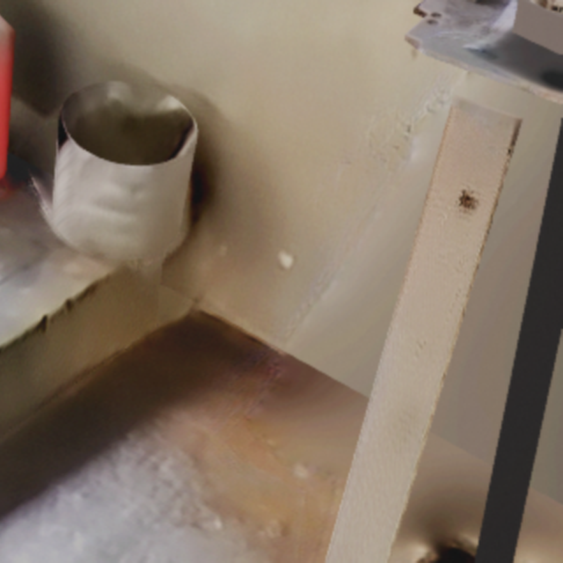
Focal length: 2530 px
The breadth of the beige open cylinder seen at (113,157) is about 15 centimetres.
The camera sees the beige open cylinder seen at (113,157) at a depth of 300 centimetres.
